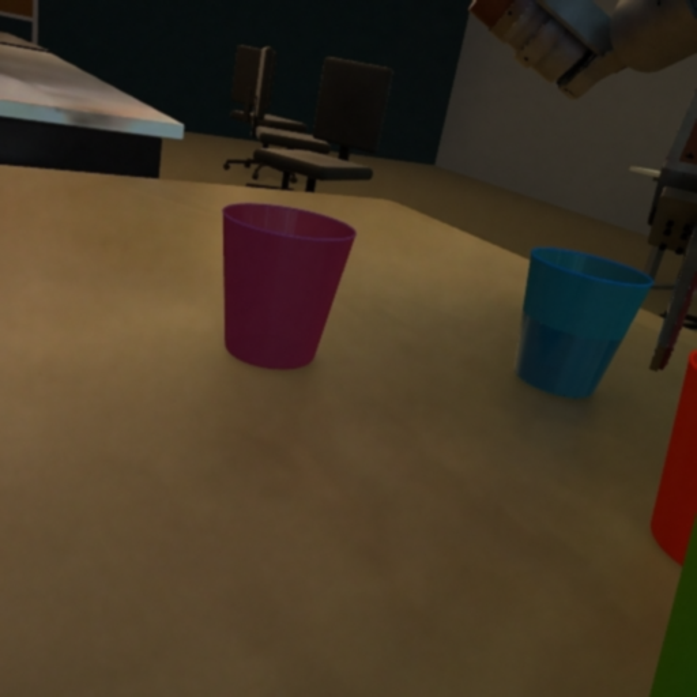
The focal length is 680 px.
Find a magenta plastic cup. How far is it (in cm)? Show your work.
Position in the image: (298, 255)
Edge pixels: (223, 278), (334, 297)
Size in the image = sqrt((334 - 223)^2 + (297 - 278)^2) = 113 px
Actual size ≈ 6.4 cm
Depth = focal length * actual size / size in the image = 680 * 6.4 / 113 = 38.5 cm
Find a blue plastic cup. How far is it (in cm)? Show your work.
Position in the image: (581, 300)
Edge pixels: (521, 314), (624, 335)
Size in the image = sqrt((624 - 521)^2 + (335 - 314)^2) = 105 px
Actual size ≈ 6.4 cm
Depth = focal length * actual size / size in the image = 680 * 6.4 / 105 = 41.4 cm
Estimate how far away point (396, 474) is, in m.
0.312
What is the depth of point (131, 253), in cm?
55.1
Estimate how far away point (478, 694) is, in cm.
20.4
